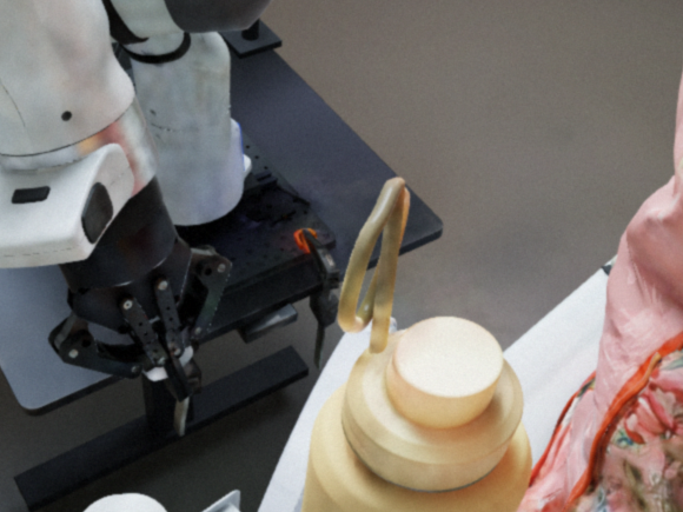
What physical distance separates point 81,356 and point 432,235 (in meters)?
0.75

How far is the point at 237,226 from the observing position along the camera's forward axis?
4.044 feet

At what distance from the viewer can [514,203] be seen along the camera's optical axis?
2.46 meters

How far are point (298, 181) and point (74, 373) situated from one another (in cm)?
42.3

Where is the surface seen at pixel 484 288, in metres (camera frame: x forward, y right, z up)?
(2.243, 0.343, -0.079)

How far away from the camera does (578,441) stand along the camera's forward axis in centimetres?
55.7

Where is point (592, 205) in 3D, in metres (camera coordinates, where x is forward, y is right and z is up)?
(2.482, 0.667, 0.134)

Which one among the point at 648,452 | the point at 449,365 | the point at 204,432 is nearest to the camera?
the point at 449,365

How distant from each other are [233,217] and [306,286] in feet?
0.48

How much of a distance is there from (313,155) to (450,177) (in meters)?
1.20

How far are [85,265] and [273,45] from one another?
1.03 metres

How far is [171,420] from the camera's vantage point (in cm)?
177.6

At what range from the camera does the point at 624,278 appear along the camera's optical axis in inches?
21.03

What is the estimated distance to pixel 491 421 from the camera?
1.090 ft

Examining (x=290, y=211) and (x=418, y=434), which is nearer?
(x=418, y=434)

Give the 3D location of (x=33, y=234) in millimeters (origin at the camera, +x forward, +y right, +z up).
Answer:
(477, -157, 11)

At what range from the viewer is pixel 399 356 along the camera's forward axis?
0.33 m

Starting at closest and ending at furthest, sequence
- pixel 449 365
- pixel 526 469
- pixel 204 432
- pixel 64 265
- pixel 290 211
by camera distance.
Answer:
1. pixel 449 365
2. pixel 526 469
3. pixel 64 265
4. pixel 290 211
5. pixel 204 432

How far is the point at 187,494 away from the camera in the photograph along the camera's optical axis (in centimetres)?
180.8

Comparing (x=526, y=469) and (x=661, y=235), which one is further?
(x=661, y=235)

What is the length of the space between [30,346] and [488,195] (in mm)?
1594

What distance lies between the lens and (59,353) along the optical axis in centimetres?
58.4
